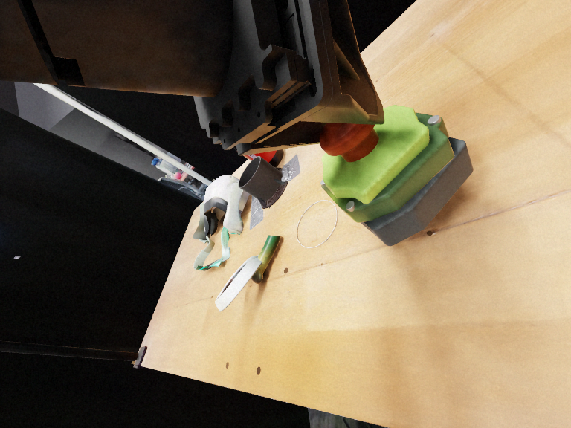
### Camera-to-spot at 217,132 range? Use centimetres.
about 12.4 centimetres

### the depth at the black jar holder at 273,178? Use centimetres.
about 43.7 centimetres

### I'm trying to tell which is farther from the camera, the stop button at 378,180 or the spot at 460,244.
the spot at 460,244

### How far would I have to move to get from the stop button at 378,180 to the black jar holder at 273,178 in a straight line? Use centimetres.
about 31.7 centimetres

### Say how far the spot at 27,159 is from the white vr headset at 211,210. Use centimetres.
about 70.2 centimetres

